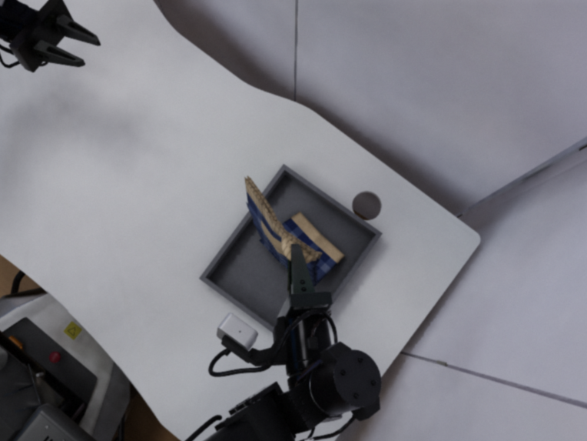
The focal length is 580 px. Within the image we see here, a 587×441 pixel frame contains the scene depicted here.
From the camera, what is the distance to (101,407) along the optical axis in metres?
1.426

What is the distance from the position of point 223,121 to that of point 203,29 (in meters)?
0.287

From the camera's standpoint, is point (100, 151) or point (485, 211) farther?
point (485, 211)

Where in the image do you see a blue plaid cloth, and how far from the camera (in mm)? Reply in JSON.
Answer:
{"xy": [322, 261], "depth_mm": 1003}

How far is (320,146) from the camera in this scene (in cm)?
106.3

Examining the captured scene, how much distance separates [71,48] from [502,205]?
875mm

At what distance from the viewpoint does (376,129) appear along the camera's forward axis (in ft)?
3.442

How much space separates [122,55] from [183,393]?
2.056 feet

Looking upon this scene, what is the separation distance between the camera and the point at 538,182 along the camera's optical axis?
0.989 m

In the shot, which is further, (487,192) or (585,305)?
(487,192)

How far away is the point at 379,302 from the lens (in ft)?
3.351

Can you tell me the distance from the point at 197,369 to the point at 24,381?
0.298 m

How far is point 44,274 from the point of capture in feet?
3.376

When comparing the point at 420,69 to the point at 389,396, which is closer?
the point at 420,69

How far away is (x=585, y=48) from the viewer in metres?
0.541

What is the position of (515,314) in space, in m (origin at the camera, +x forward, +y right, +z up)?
(0.688, 0.263, -0.111)

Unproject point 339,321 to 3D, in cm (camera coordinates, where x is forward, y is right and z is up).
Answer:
(101.7, 8.1, -17.6)

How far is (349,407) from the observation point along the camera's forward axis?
22.92 inches
